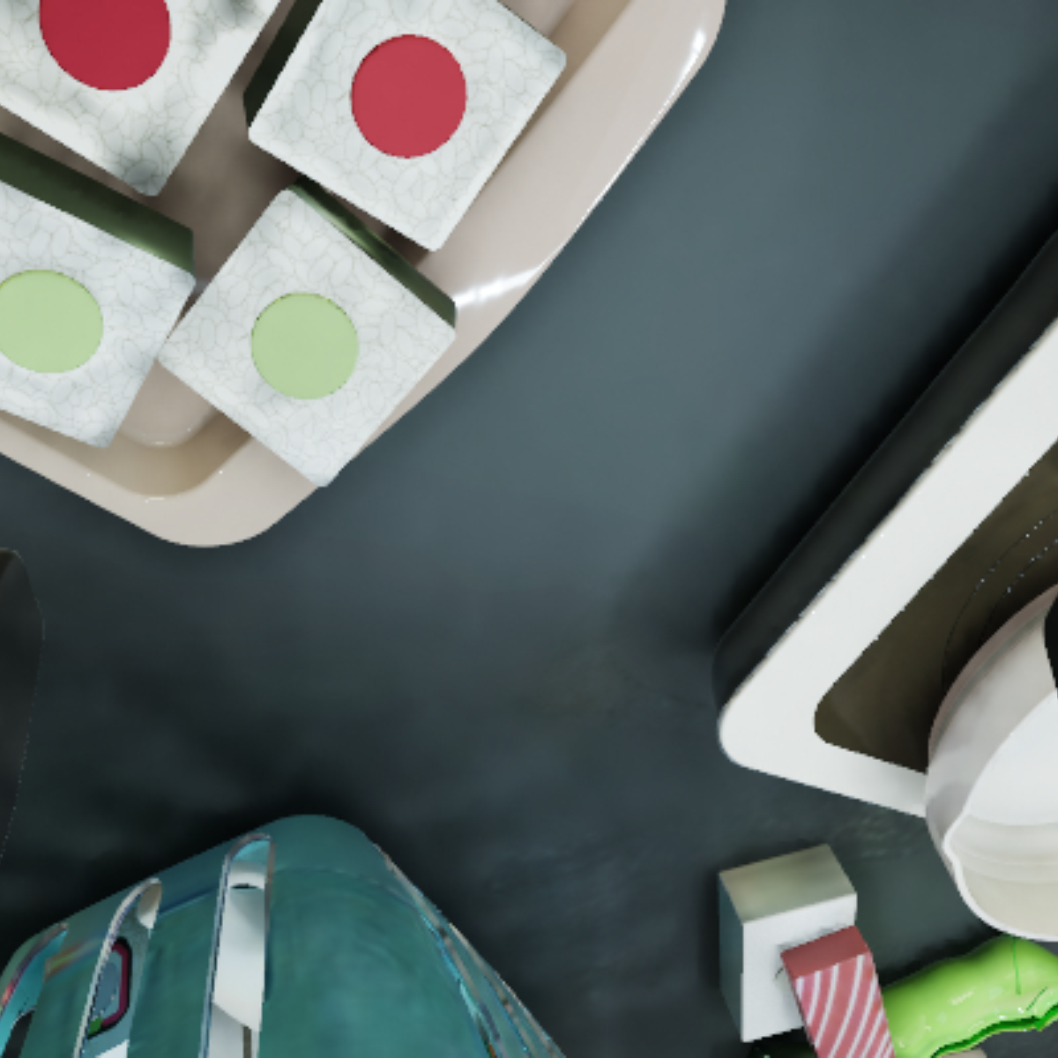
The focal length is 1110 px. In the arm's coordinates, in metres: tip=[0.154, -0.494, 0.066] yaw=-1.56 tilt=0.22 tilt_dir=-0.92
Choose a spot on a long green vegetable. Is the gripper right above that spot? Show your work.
Long green vegetable: pixel (916, 1003)
Going straight down, the gripper lands at: (373, 182)
Offset right in the picture ~ 0.189 m
Offset up in the picture ~ -0.306 m
Picture right, in the arm's axes = (cos(yaw), sin(yaw)) = (cos(-1.56), sin(-1.56)) = (0.011, -1.000)
Picture up, in the arm's axes = (-sin(yaw), cos(yaw)) = (1.000, 0.011)
Move = offset right * picture right + offset up * picture up = 0.189 * (0.011, -1.000) + (-0.306) * (1.000, 0.011) = (-0.304, -0.192) m
New position = tip + move = (0.154, -0.494) + (-0.304, -0.192) = (-0.150, -0.686) m
Length of the move = sqrt((-0.304)**2 + (-0.192)**2) = 0.360 m
Lined up (within 0.02 m)? 0.360 >= 0.02, so no
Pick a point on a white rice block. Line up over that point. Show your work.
White rice block: pixel (792, 892)
Going straight down, the gripper lands at: (373, 182)
Offset right in the picture ~ 0.127 m
Offset up in the picture ~ -0.229 m
Picture right, in the arm's axes = (cos(yaw), sin(yaw)) = (cos(-1.56), sin(-1.56)) = (0.011, -1.000)
Picture up, in the arm's axes = (-sin(yaw), cos(yaw)) = (1.000, 0.011)
Move = offset right * picture right + offset up * picture up = 0.127 * (0.011, -1.000) + (-0.229) * (1.000, 0.011) = (-0.228, -0.130) m
New position = tip + move = (0.154, -0.494) + (-0.228, -0.130) = (-0.074, -0.624) m
Length of the move = sqrt((-0.228)**2 + (-0.130)**2) = 0.262 m
Lined up already (within 0.02 m)? 0.262 >= 0.02, so no
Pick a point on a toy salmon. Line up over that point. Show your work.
Toy salmon: pixel (821, 979)
Going straight down, the gripper lands at: (373, 182)
Offset right in the picture ~ 0.131 m
Offset up in the picture ~ -0.249 m
Picture right, in the arm's axes = (cos(yaw), sin(yaw)) = (cos(-1.56), sin(-1.56)) = (0.011, -1.000)
Picture up, in the arm's axes = (-sin(yaw), cos(yaw)) = (1.000, 0.011)
Move = offset right * picture right + offset up * picture up = 0.131 * (0.011, -1.000) + (-0.249) * (1.000, 0.011) = (-0.248, -0.134) m
New position = tip + move = (0.154, -0.494) + (-0.248, -0.134) = (-0.094, -0.628) m
Length of the move = sqrt((-0.248)**2 + (-0.134)**2) = 0.282 m
Lined up already (within 0.02 m)? 0.282 >= 0.02, so no
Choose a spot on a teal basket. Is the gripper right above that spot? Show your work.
Teal basket: pixel (411, 998)
Going straight down, the gripper lands at: (373, 182)
Offset right in the picture ~ -0.002 m
Offset up in the picture ~ -0.159 m
Picture right, in the arm's axes = (cos(yaw), sin(yaw)) = (cos(-1.56), sin(-1.56)) = (0.011, -1.000)
Picture up, in the arm's axes = (-sin(yaw), cos(yaw)) = (1.000, 0.011)
Move = offset right * picture right + offset up * picture up = -0.002 * (0.011, -1.000) + (-0.159) * (1.000, 0.011) = (-0.159, 0.000) m
New position = tip + move = (0.154, -0.494) + (-0.159, 0.000) = (-0.005, -0.494) m
Length of the move = sqrt((-0.159)**2 + 0.000**2) = 0.159 m
Lined up (within 0.02 m)? 0.159 >= 0.02, so no
